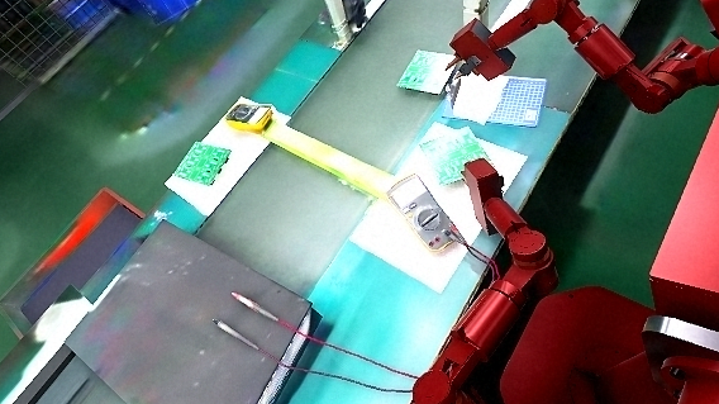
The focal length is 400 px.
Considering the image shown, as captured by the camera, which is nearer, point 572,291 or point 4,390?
point 4,390

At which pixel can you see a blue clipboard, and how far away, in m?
(514, 112), 1.039 m

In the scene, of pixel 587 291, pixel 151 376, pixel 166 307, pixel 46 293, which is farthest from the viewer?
pixel 46 293

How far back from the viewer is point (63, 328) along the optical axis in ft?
3.346

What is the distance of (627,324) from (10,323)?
199.3 cm

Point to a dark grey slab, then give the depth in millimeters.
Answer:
(152, 364), 831 millimeters

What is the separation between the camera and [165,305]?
0.895 metres

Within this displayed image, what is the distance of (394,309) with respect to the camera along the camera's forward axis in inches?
33.81

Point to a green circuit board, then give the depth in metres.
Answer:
[439,150], 0.996 metres

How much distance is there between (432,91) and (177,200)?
2.629 feet

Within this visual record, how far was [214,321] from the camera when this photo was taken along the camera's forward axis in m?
0.839

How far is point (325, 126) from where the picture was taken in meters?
1.185

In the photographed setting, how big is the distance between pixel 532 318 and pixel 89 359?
1.244 metres

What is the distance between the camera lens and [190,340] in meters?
0.839

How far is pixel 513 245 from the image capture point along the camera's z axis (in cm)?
68.5

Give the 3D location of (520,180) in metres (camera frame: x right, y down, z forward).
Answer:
(0.374, -0.050, 0.944)

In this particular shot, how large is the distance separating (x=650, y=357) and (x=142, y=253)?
3.343 ft

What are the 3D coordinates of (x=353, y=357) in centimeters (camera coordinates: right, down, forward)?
(-1.3, 32.4, 82.7)

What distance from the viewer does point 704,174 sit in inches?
14.95

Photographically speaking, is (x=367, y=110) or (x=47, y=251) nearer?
(x=367, y=110)
